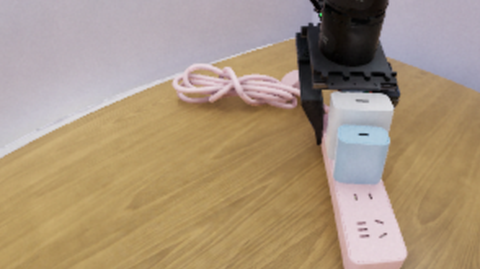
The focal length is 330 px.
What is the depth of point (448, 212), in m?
0.29
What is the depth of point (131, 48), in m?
0.47
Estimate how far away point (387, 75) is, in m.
0.29
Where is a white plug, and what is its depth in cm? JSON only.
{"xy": [345, 106], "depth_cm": 27.3}
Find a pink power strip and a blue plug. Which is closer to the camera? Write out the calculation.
Pink power strip: at (376, 243), depth ~ 22.8 cm
Blue plug: at (361, 142), depth ~ 25.4 cm
Comparison: 22.8 < 25.4
Closer to the camera: pink power strip
